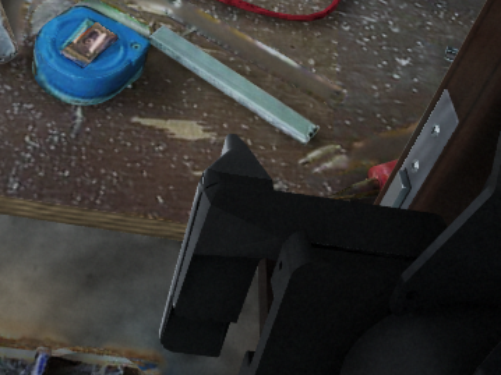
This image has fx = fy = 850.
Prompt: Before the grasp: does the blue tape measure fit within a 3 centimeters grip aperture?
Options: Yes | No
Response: No

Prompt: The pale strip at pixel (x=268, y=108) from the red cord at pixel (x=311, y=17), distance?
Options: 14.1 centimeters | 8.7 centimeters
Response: 8.7 centimeters

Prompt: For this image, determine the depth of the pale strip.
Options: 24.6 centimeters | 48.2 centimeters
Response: 48.2 centimeters

